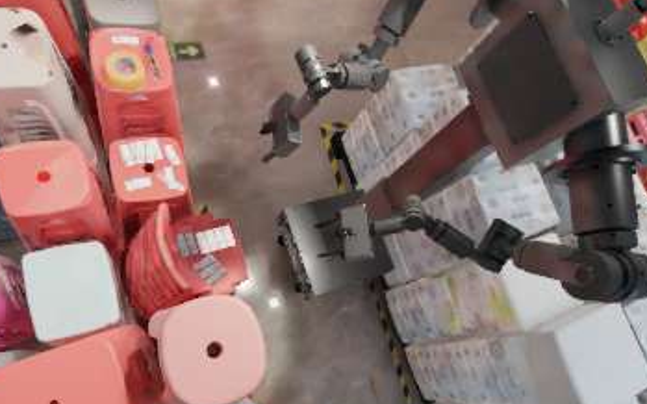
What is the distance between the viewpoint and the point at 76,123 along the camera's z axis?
1527 millimetres

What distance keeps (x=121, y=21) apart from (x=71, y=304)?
114.6 centimetres

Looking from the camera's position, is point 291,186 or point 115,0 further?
point 291,186

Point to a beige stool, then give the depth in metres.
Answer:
(2, 67), 1.274 metres

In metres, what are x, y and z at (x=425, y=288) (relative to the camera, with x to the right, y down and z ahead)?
(0.559, 0.480, 2.109)

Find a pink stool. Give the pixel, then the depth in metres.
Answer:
[188,336], 0.854 metres

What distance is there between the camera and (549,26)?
944 millimetres

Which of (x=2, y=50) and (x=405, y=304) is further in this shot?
(x=405, y=304)

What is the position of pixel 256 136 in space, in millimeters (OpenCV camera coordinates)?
(-465, -438, 2744)

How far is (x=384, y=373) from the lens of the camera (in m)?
2.389

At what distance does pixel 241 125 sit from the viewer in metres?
2.738

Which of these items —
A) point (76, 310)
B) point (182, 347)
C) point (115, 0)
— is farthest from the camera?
point (115, 0)

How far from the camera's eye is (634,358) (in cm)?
158.2

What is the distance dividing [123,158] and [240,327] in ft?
3.298

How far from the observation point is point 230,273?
159.2 cm

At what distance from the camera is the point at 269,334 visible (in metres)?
2.237

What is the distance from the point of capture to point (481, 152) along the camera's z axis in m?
1.221

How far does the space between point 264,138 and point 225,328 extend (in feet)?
6.621

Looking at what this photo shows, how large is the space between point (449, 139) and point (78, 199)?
1.286 meters
